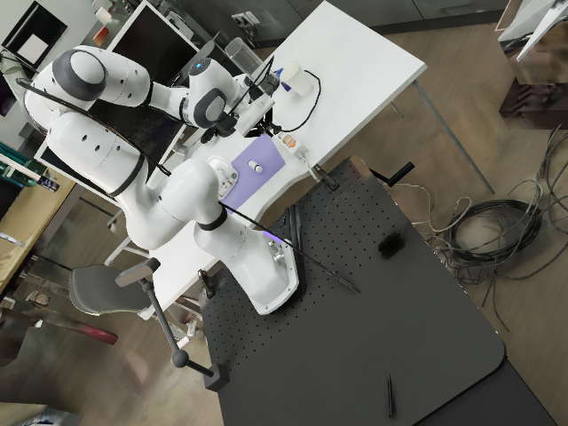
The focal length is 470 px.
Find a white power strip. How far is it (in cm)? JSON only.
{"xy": [301, 152], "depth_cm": 154.7}
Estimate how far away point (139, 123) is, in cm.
190.4
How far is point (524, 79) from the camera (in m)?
1.768
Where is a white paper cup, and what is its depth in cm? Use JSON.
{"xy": [295, 77], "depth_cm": 166.0}
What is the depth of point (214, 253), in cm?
116.1
